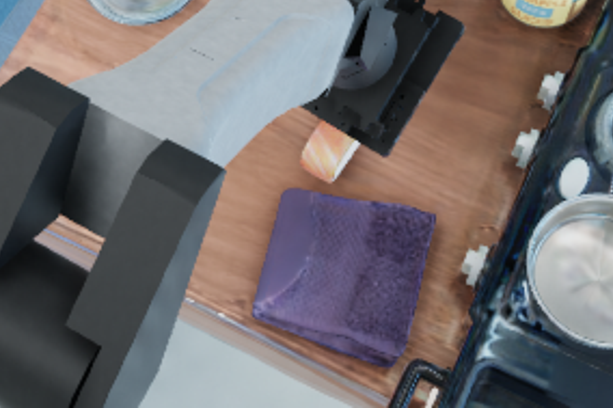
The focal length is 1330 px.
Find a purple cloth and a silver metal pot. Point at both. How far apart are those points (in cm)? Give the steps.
Purple cloth: pixel (352, 268), depth ≈ 90.3 cm
Silver metal pot: pixel (594, 288), depth ≈ 84.7 cm
Offset in the image plane ≈ 14.8 cm
Depth offset = 90.3 − 84.7 = 5.6 cm
Distance = √(offset in the image plane² + depth offset²) = √(14.8² + 5.6²) = 15.8 cm
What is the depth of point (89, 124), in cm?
51.5
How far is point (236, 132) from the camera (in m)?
0.574
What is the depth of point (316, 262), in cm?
90.7
